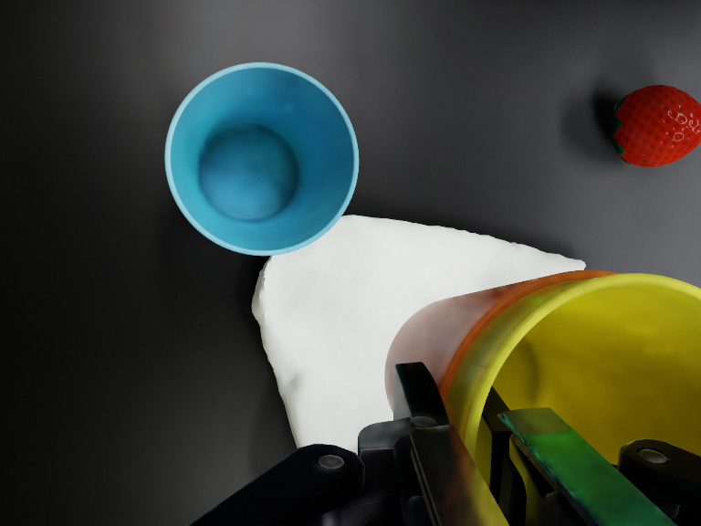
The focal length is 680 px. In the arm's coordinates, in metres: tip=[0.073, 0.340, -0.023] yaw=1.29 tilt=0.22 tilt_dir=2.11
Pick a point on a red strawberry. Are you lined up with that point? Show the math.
Red strawberry: at (639, 129)
Where the gripper would land: (423, 395)
Error right in the image: about 0.179 m
Error up in the image: about 0.097 m
Image right, in the arm's axes = (cos(yaw), sin(yaw)) = (cos(1.29), sin(1.29)) = (0.277, 0.961)
Image up, in the arm's axes = (-sin(yaw), cos(yaw)) = (-0.961, 0.277)
Move = error right * image right + error up * image up = 0.179 * (0.277, 0.961) + 0.097 * (-0.961, 0.277) = (-0.044, 0.199) m
Target = tip + move = (0.073, 0.340) + (-0.044, 0.199) = (0.029, 0.539) m
Distance to move = sqrt((-0.044)^2 + 0.199^2) = 0.204 m
Lined up (within 0.02 m)? 0.204 >= 0.02, so no
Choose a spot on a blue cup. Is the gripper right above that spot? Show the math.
Blue cup: at (275, 177)
Where the gripper would land: (423, 395)
Error right in the image: about -0.018 m
Error up in the image: about 0.068 m
Image right, in the arm's axes = (cos(yaw), sin(yaw)) = (cos(1.29), sin(1.29)) = (0.277, 0.961)
Image up, in the arm's axes = (-sin(yaw), cos(yaw)) = (-0.961, 0.277)
Move = error right * image right + error up * image up = -0.018 * (0.277, 0.961) + 0.068 * (-0.961, 0.277) = (-0.070, 0.002) m
Target = tip + move = (0.073, 0.340) + (-0.070, 0.002) = (0.003, 0.342) m
Distance to move = sqrt((-0.070)^2 + 0.002^2) = 0.070 m
Lined up (within 0.02 m)? 0.070 >= 0.02, so no
